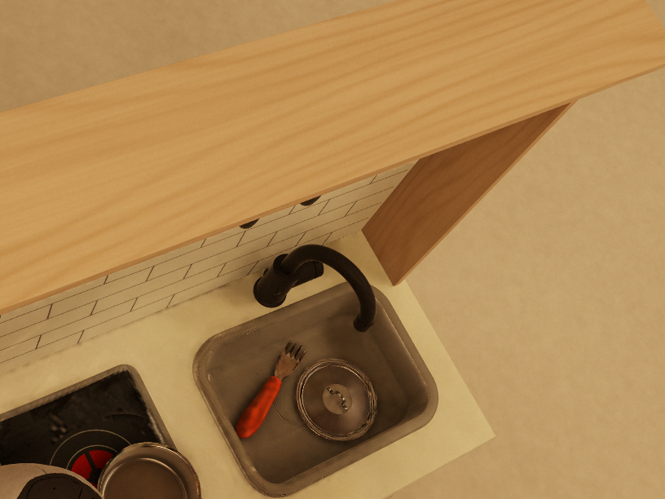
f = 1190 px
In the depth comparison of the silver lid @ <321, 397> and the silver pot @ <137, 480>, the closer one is the silver pot.
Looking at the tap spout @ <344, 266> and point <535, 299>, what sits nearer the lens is the tap spout @ <344, 266>.
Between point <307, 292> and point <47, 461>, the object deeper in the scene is point <307, 292>.
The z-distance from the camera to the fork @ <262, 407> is 128 cm.
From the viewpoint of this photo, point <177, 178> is 72 cm away.
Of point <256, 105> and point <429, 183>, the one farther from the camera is point <429, 183>.
